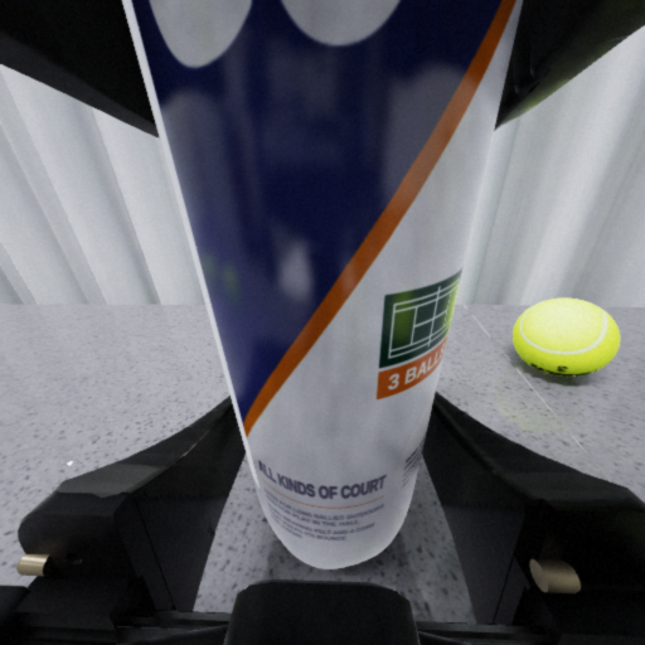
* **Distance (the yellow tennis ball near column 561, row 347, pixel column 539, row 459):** 185 mm
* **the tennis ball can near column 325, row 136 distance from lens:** 35 mm
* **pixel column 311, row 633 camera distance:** 25 mm
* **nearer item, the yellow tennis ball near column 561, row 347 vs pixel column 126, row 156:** The yellow tennis ball near column 561, row 347
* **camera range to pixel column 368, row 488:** 75 mm
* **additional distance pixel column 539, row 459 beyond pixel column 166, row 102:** 25 mm
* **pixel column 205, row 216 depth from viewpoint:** 46 mm
